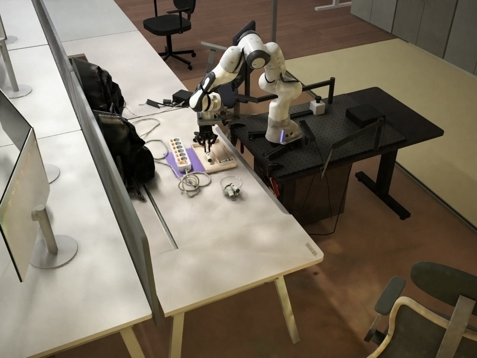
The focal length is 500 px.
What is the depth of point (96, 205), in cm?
256.4
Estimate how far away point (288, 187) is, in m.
3.35
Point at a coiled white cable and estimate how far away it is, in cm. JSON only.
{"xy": [186, 177], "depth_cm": 260.0}
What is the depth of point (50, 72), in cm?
388.1
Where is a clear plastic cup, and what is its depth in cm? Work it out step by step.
Pixel: (232, 179)
Edges: (221, 187), (241, 187)
Size in pixels = 241 - 221 = 20 px
Real size ~ 10.2 cm
Distance = focal length * real size / size in pixels = 500 * 10.2 / 20 = 255.0 cm
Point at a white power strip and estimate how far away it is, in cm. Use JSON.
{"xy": [176, 151], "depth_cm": 289.2}
